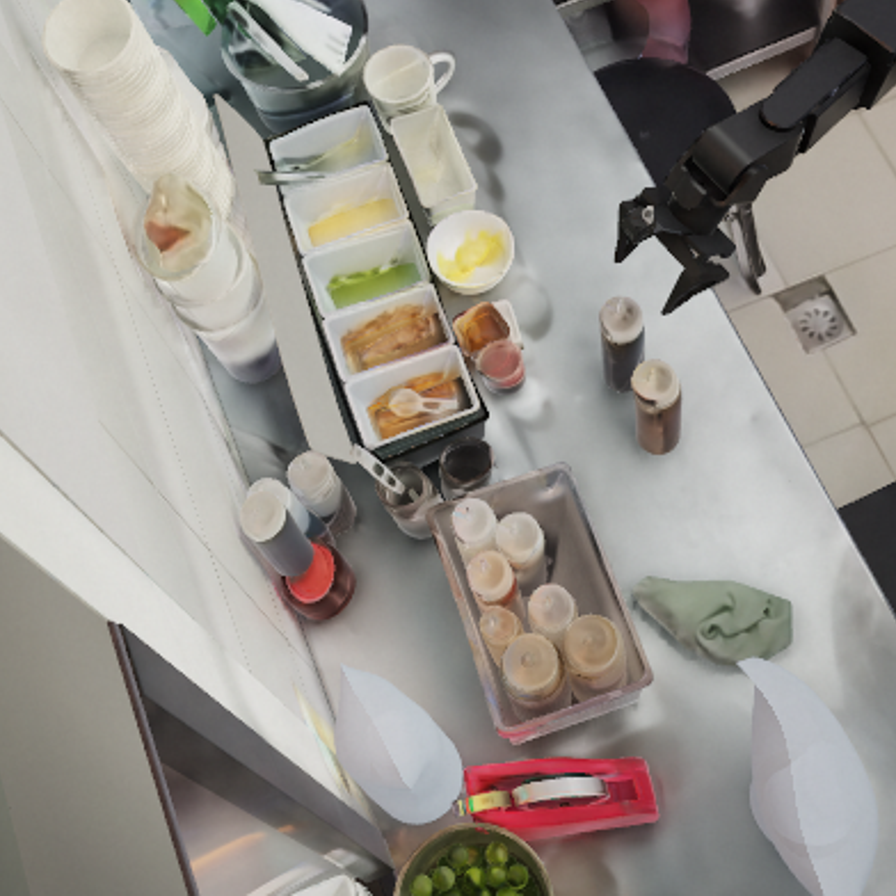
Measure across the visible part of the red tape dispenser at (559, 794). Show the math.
Physical span ~ 8.1 cm
Endpoints: (556, 756), (564, 833)
Span in pixels = sqrt((564 - 556)**2 + (833 - 756)**2) = 77 px
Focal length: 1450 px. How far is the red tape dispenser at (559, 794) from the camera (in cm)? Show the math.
Distance = focal length * physical span / span in pixels = 1450 * 8.1 / 77 = 152.5 cm
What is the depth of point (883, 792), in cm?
152.3
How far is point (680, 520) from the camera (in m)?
1.669
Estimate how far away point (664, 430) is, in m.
1.636
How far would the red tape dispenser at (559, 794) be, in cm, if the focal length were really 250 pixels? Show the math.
Distance = focal length * physical span / span in pixels = 250 * 8.1 / 77 = 26.3 cm
